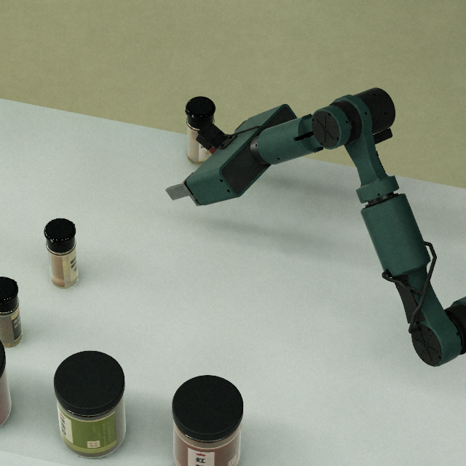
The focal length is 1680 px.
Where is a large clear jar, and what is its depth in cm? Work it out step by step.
Position in the image: (96, 436)
Edge pixels: (59, 428), (125, 424)
Span in pixels = √((125 - 59)² + (428 - 424)²) = 66 px
True span ≈ 8.2 cm
Depth = focal length · true span / span in pixels = 1680 · 8.2 / 66 = 208.7 cm
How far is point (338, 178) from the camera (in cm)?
239.0
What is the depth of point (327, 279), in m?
2.278
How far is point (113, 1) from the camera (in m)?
3.685
